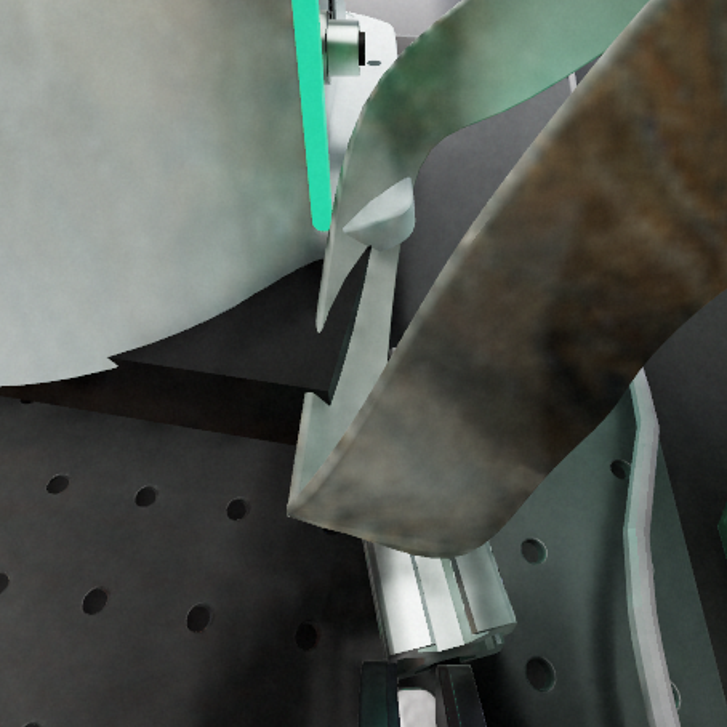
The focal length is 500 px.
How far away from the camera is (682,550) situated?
0.132 meters

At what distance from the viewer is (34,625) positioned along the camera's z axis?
0.126 m

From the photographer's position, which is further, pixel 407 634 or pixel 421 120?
pixel 421 120

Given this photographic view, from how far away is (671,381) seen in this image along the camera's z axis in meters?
0.178

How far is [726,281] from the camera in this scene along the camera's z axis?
0.054 meters

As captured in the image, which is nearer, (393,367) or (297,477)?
(393,367)

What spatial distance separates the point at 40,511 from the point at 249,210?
0.101 metres

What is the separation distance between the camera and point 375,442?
0.072 meters

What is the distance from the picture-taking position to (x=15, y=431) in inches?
6.18

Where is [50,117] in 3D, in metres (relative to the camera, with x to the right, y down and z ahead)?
(-0.051, -0.040, 0.078)

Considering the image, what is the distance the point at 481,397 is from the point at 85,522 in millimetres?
120

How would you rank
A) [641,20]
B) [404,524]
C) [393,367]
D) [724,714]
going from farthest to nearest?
1. [724,714]
2. [404,524]
3. [393,367]
4. [641,20]

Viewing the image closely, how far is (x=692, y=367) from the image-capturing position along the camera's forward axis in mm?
181

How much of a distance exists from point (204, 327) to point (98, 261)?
0.083ft

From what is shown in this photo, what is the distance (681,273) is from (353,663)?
0.107 meters

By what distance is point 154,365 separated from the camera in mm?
107

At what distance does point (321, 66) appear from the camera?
0.096m

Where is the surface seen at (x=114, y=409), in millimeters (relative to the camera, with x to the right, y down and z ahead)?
(-61, 10, 126)

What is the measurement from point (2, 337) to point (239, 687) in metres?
0.088

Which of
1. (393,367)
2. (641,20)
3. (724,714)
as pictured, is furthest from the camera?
(724,714)

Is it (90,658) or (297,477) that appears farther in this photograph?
(90,658)

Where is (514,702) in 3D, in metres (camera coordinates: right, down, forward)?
(0.032, 0.070, 0.115)

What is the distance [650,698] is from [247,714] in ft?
0.256
